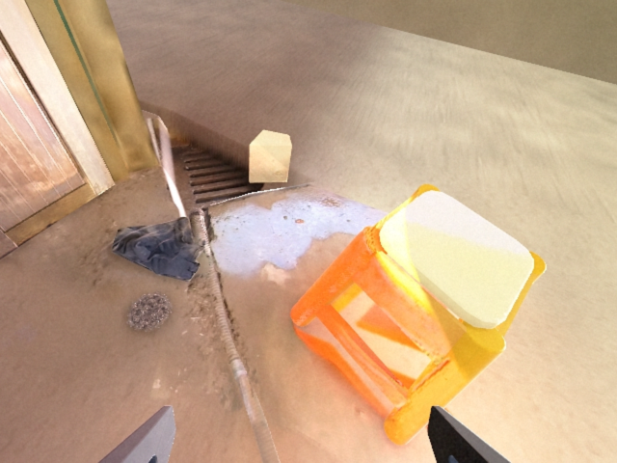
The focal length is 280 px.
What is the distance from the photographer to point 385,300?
15.31 inches

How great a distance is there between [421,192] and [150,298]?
1.740ft

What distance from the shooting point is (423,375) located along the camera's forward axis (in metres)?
0.388

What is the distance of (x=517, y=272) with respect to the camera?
14.64 inches

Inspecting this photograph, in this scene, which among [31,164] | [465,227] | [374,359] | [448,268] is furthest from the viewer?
[31,164]

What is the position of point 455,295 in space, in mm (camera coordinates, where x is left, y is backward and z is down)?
(-167, -331, 73)

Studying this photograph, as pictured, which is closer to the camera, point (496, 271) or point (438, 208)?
point (496, 271)

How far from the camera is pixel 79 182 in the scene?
649mm

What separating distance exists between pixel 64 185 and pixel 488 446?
0.827 m

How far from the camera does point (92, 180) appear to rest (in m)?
0.669

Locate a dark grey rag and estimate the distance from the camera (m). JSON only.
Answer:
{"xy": [160, 250], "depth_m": 0.602}

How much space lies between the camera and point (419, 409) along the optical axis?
39.8 cm

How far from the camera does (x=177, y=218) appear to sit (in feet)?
2.266

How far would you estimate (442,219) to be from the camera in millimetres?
415

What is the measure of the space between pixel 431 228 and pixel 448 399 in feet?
0.721

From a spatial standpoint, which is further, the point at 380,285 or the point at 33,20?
the point at 33,20

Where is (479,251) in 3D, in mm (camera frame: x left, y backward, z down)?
(-225, -386, 26)

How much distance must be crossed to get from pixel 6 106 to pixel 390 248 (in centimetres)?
69.5

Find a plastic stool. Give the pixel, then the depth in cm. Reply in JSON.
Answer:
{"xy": [469, 245], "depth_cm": 39.0}
